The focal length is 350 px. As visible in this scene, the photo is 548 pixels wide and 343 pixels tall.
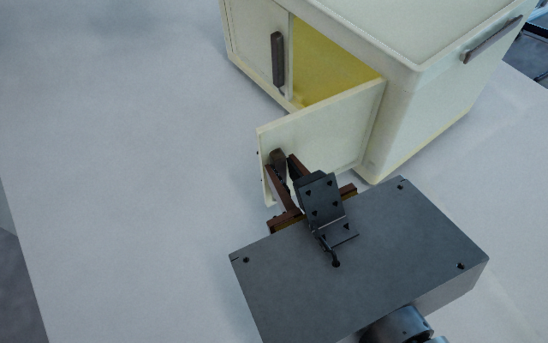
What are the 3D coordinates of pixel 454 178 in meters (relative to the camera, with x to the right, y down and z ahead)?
(0.223, 0.009, 0.437)

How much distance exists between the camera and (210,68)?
56.0cm

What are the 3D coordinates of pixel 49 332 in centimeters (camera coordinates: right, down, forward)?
(-23.1, 16.5, 36.2)

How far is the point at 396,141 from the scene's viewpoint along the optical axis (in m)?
0.357

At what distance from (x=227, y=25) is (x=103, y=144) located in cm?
23.9

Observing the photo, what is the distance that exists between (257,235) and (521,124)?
0.385 m

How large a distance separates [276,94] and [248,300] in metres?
0.332

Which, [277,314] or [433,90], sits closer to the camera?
[277,314]

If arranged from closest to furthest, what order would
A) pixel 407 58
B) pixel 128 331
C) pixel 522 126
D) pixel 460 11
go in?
1. pixel 407 58
2. pixel 460 11
3. pixel 128 331
4. pixel 522 126

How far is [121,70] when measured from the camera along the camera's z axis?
22.24 inches

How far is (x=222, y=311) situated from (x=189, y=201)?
5.42 inches

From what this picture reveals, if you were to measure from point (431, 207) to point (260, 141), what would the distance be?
0.448 feet

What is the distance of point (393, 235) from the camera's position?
23.3cm

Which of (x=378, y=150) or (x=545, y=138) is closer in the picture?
(x=378, y=150)

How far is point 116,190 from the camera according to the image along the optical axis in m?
0.448

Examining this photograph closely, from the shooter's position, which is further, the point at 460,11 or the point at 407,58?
the point at 460,11

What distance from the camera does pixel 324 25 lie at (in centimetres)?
32.8

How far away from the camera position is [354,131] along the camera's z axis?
349 mm

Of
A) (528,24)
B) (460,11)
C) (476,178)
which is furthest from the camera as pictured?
(528,24)

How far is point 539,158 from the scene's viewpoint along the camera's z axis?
1.468 ft

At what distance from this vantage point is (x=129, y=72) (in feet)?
1.844

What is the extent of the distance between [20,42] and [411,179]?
67.8cm

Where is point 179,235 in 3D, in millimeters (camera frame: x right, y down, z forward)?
(-111, 75, 412)
